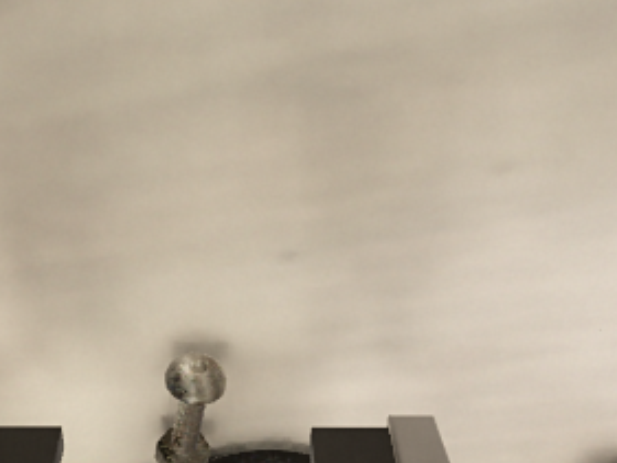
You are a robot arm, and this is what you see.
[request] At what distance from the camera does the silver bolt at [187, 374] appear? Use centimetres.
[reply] 10.7 centimetres.
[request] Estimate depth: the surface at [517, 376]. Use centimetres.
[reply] Its depth is about 11.8 centimetres.
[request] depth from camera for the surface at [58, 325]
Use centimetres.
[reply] Looks like 10.9 centimetres.
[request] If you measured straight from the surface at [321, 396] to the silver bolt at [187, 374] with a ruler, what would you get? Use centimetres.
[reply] 2.0 centimetres
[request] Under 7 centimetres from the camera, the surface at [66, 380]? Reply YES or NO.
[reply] NO
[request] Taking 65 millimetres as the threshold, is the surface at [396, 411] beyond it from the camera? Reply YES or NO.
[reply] YES
